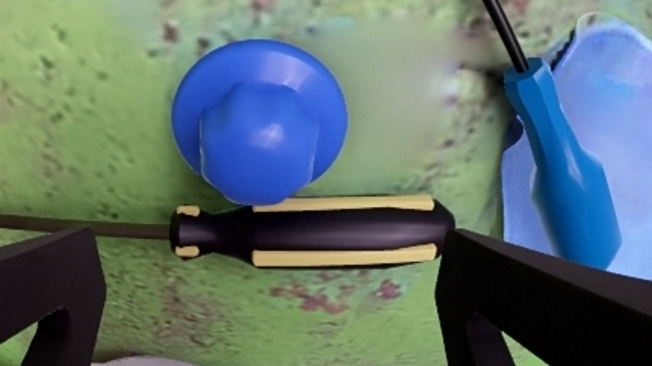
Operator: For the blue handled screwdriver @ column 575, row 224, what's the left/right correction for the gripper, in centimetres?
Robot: right 10.0
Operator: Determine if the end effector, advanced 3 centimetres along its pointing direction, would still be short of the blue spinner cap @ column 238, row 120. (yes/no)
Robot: Yes.
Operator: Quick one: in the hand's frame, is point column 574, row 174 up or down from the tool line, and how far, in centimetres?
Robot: down 1.2
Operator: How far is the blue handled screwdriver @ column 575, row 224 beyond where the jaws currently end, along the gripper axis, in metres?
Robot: 0.053
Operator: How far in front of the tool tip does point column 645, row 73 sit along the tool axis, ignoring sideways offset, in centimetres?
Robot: 7.6
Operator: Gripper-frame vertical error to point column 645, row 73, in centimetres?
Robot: up 1.9
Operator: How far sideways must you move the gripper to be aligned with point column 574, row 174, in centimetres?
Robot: right 9.6
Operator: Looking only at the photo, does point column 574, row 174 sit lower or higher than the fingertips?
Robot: Higher.
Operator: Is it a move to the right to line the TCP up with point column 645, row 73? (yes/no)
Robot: Yes.
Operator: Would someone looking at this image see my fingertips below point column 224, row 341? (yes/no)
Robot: No.
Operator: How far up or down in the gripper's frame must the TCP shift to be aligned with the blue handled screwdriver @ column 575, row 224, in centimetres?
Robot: down 2.9
